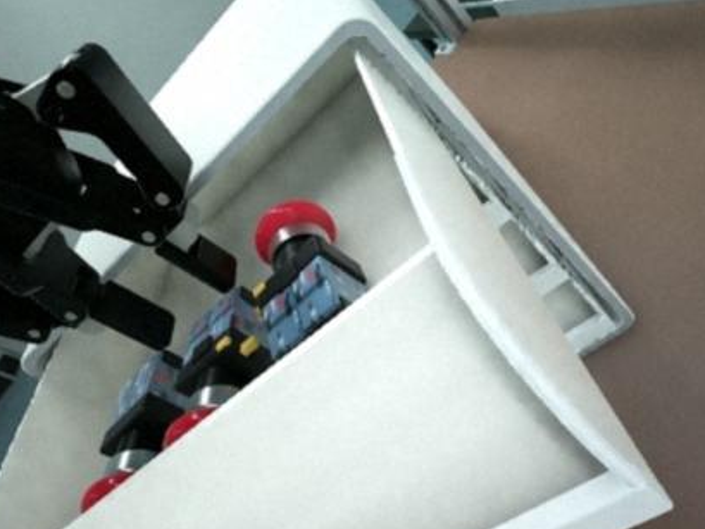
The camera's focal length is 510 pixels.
[INFO] farther of point (697, 510) and point (654, 169): Point (654, 169).
[INFO] front-most of point (414, 28), point (431, 397): Point (431, 397).
[INFO] point (240, 504) → point (557, 516) length: 9.4 cm.
[INFO] more remote of point (281, 64) and point (240, 504): Point (281, 64).
[INFO] point (557, 516) camera depth: 11.1 cm.
[INFO] est. distance point (654, 169) to point (281, 64): 32.8 cm.
